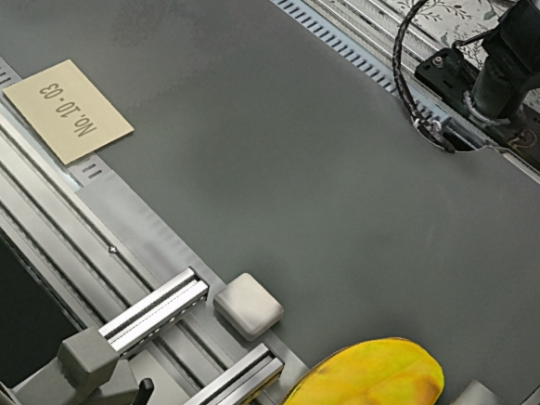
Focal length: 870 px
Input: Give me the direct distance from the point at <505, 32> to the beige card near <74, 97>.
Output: 502 mm
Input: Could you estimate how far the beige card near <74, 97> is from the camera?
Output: 1000 mm
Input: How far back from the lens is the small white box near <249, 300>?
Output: 854 mm
